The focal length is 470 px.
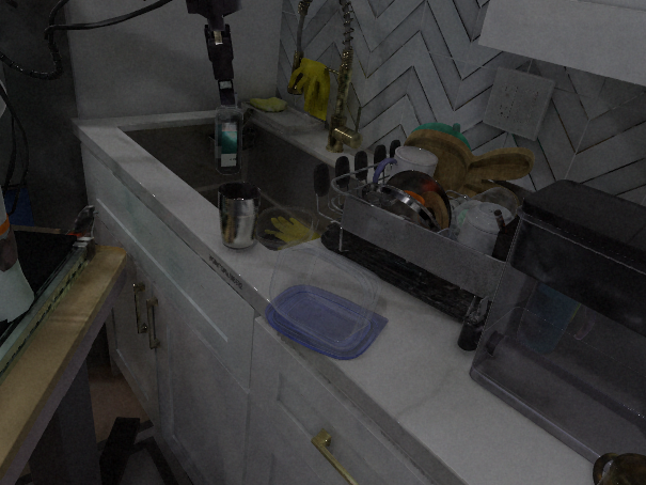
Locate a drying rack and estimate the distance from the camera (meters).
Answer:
(448, 266), 0.682 meters

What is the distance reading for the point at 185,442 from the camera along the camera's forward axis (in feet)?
4.143

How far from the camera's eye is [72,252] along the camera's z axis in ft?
3.355

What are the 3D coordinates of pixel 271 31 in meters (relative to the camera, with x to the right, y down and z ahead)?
(-0.160, -0.664, 1.501)

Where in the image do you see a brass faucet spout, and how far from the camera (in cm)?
[341, 104], 125.0 cm

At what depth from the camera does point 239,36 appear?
4.727 ft

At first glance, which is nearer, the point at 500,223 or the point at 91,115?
the point at 500,223

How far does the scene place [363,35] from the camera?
49.78 inches

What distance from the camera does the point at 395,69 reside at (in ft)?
3.973

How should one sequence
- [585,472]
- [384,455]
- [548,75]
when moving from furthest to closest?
1. [548,75]
2. [384,455]
3. [585,472]

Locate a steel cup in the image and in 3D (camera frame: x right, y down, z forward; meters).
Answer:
(245, 214), at (-0.124, -0.046, 0.769)

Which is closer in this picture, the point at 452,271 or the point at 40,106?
the point at 452,271

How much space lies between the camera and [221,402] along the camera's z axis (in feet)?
3.281

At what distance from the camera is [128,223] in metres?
1.164

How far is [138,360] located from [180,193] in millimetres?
663

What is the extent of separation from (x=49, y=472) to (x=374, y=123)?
110.0 centimetres

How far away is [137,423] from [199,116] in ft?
3.065

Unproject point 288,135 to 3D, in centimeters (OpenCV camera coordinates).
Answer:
(-9.8, -31.2, 138.7)

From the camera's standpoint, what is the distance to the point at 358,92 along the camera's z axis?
1.329m

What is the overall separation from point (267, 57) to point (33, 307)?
1.032 m
